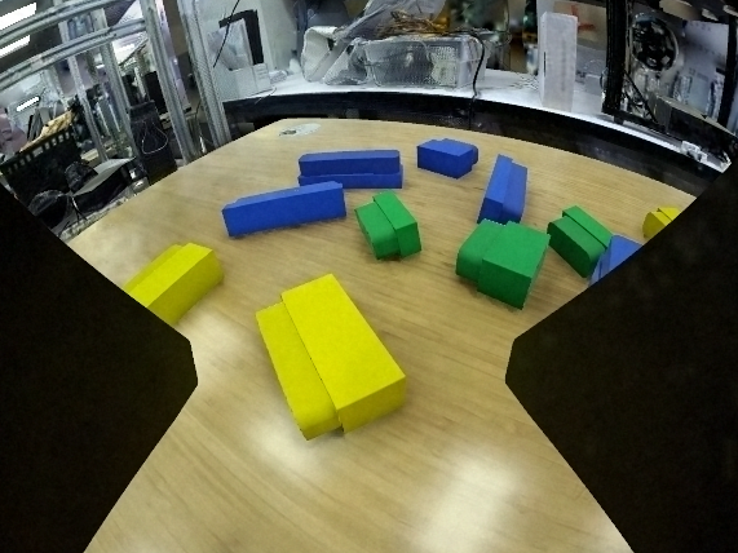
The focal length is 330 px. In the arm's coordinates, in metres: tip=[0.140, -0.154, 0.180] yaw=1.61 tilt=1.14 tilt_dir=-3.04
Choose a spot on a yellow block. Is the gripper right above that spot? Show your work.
Yellow block: at (310, 323)
Going straight down, the gripper lands at: (377, 489)
Error right in the image ~ -0.032 m
Error up in the image ~ 0.090 m
Image right, in the arm's axes = (cos(yaw), sin(yaw)) = (cos(1.61), sin(1.61)) = (-0.039, 0.999)
Image up, in the arm's axes = (-sin(yaw), cos(yaw)) = (-0.999, -0.039)
Move = error right * image right + error up * image up = -0.032 * (-0.039, 0.999) + 0.090 * (-0.999, -0.039) = (-0.089, -0.035) m
New position = tip + move = (0.140, -0.154) + (-0.089, -0.035) = (0.051, -0.189) m
Distance to move = sqrt((-0.089)**2 + (-0.035)**2) = 0.096 m
Lined up (within 0.02 m)? 0.096 >= 0.02, so no
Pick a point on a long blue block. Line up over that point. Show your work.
Long blue block: at (314, 202)
Going straight down, the gripper lands at: (377, 489)
Error right in the image ~ -0.042 m
Error up in the image ~ 0.261 m
Image right, in the arm's axes = (cos(yaw), sin(yaw)) = (cos(1.61), sin(1.61)) = (-0.039, 0.999)
Image up, in the arm's axes = (-sin(yaw), cos(yaw)) = (-0.999, -0.039)
Move = error right * image right + error up * image up = -0.042 * (-0.039, 0.999) + 0.261 * (-0.999, -0.039) = (-0.259, -0.052) m
New position = tip + move = (0.140, -0.154) + (-0.259, -0.052) = (-0.119, -0.206) m
Distance to move = sqrt((-0.259)**2 + (-0.052)**2) = 0.264 m
Lined up to begin with (within 0.02 m)? 0.264 >= 0.02, so no
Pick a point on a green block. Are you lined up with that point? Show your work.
Green block: at (390, 225)
Going straight down, the gripper lands at: (377, 489)
Error right in the image ~ 0.027 m
Error up in the image ~ 0.192 m
Image right, in the arm's axes = (cos(yaw), sin(yaw)) = (cos(1.61), sin(1.61)) = (-0.039, 0.999)
Image up, in the arm's axes = (-sin(yaw), cos(yaw)) = (-0.999, -0.039)
Move = error right * image right + error up * image up = 0.027 * (-0.039, 0.999) + 0.192 * (-0.999, -0.039) = (-0.193, 0.019) m
New position = tip + move = (0.140, -0.154) + (-0.193, 0.019) = (-0.053, -0.135) m
Distance to move = sqrt((-0.193)**2 + 0.019**2) = 0.194 m
Lined up (within 0.02 m)? 0.194 >= 0.02, so no
